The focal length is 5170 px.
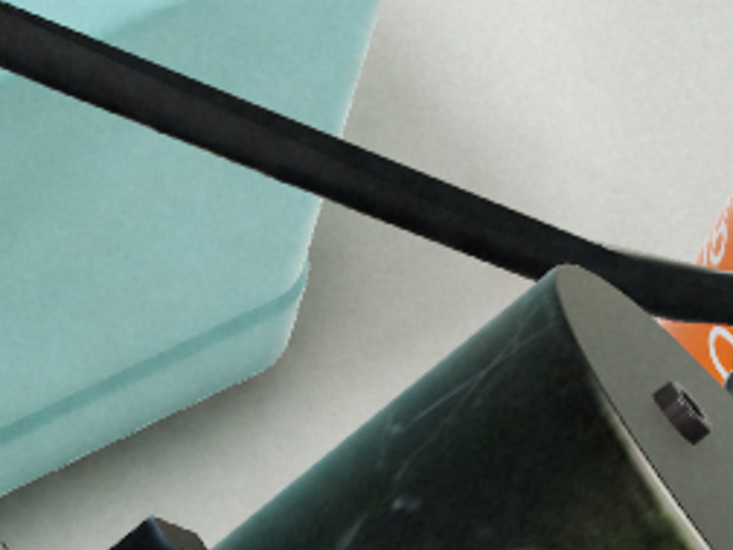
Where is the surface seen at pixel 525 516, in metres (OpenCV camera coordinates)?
(0.012, 0.019, 0.398)

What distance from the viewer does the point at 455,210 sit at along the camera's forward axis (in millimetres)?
478

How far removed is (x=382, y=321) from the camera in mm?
793

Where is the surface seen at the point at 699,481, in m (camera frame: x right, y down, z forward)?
(0.026, 0.016, 0.406)

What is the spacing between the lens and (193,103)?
0.467 meters

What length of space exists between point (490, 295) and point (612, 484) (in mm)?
408

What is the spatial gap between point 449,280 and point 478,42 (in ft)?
0.169

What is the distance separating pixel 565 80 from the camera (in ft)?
2.746

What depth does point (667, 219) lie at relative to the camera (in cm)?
82.5

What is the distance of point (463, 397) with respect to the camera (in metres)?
0.410

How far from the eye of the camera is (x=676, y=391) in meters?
0.414

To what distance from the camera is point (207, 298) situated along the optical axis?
29.55 inches

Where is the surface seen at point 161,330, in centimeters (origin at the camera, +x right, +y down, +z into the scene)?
(-3.0, 0.8, 74.8)

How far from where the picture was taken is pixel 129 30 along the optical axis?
0.677 metres

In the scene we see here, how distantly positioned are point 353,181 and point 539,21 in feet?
1.221

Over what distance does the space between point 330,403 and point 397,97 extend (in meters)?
0.065
